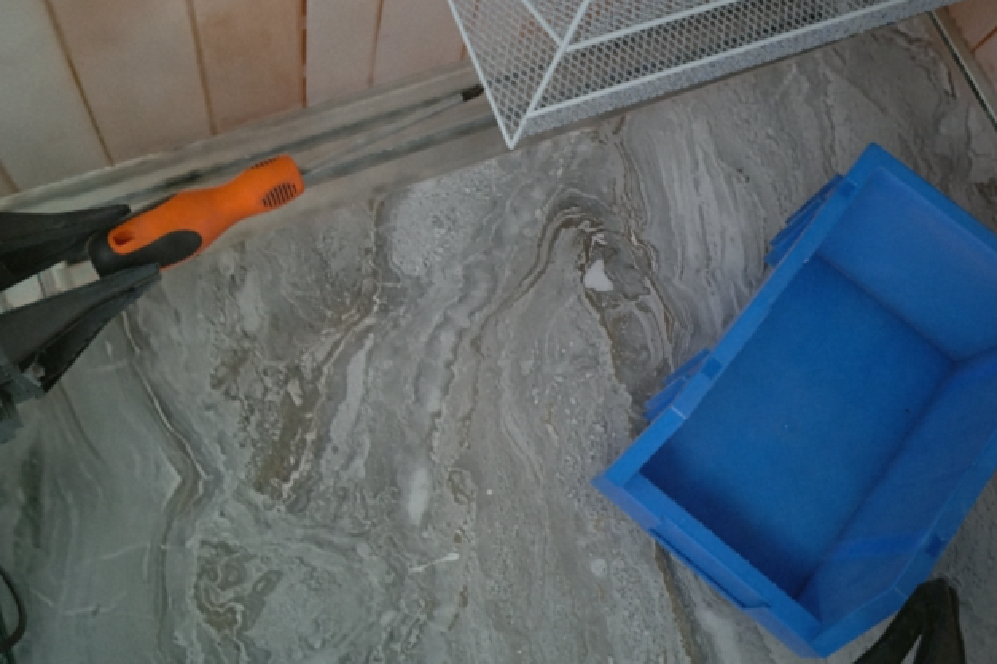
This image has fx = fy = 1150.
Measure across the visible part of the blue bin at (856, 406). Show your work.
Physical size: about 25.2 cm
Opposite edges: (711, 587), (988, 227)
Apparent size = sqrt((988 - 711)^2 + (587 - 227)^2) = 454 px
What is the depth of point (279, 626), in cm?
64.4
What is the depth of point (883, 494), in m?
0.673
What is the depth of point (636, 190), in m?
0.749
